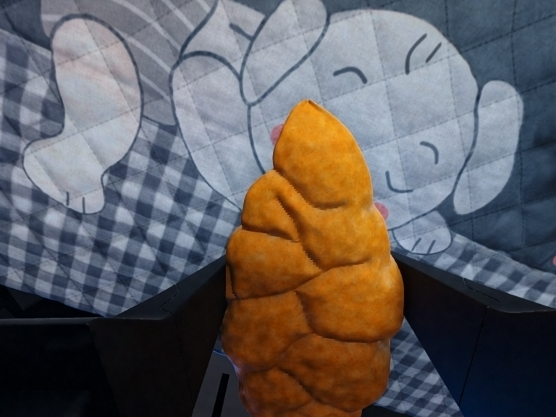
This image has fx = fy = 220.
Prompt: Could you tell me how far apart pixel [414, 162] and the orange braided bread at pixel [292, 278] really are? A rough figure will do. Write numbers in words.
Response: Eleven centimetres.

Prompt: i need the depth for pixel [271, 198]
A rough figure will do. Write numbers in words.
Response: Eight centimetres.

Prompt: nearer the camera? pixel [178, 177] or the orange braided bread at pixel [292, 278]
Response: The orange braided bread at pixel [292, 278].

